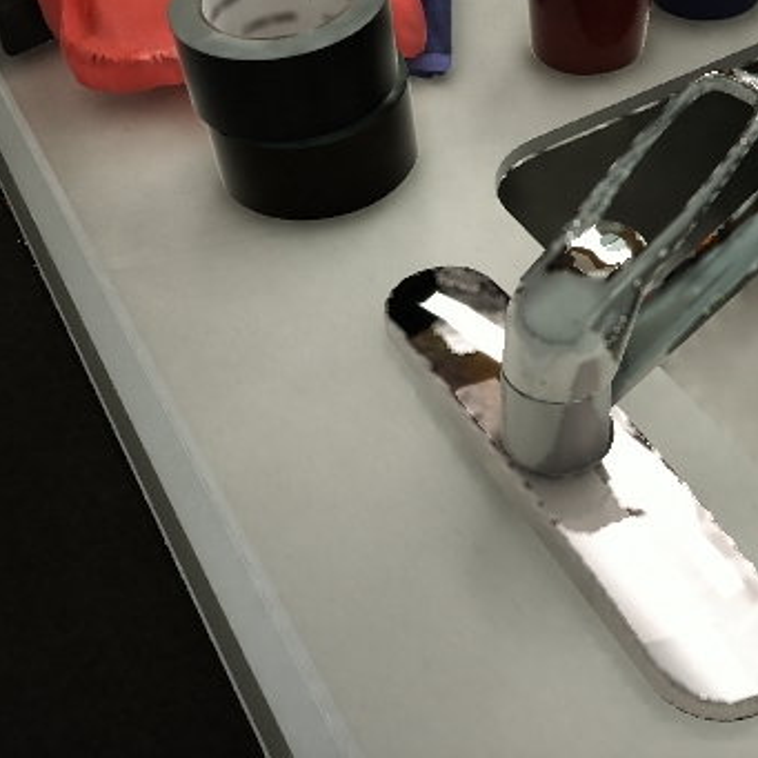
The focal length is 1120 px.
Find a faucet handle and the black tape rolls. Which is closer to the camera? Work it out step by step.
Faucet handle: pixel (603, 272), depth ≈ 40.2 cm
Black tape rolls: pixel (383, 152), depth ≈ 58.9 cm
Depths: 40.2 < 58.9
Closer: faucet handle
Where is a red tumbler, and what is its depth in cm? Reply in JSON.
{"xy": [601, 10], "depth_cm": 63.7}
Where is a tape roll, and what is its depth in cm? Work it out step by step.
Location: (238, 21)
Edge pixels: (178, 58), (392, 23)
Span in the image = √((392 − 178)² + (58 − 23)²) = 217 px
Actual span ≈ 10.8 cm
Distance = focal length × actual span ÷ span in the image = 1120 × 10.8 ÷ 217 = 55.7 cm
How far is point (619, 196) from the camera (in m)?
0.706
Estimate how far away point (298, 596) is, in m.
0.444
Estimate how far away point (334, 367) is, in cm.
52.7
